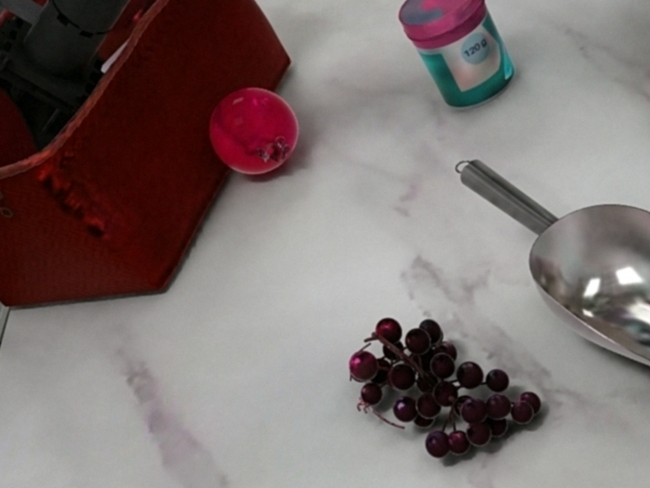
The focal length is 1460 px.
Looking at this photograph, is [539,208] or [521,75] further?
[521,75]

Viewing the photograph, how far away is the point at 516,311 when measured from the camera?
1.029 meters

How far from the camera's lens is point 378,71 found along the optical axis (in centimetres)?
138.8

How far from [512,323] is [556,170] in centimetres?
16.7

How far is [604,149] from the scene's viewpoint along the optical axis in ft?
3.689

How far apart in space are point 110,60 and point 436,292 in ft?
1.809

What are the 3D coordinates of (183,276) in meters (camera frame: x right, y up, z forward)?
(-0.124, -0.028, 1.273)

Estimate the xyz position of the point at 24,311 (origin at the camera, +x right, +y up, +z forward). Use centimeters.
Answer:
(-28.2, -6.3, 136.0)

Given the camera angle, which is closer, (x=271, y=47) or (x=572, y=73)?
(x=572, y=73)

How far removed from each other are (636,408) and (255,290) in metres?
0.393

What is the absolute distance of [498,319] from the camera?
40.61 inches

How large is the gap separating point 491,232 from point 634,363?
0.207 m

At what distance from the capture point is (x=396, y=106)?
4.336 ft

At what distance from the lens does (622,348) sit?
2.928 ft

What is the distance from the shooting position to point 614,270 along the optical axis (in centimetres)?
99.5

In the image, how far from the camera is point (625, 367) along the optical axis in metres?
0.937

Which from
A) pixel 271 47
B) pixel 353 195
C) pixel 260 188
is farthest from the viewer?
pixel 271 47
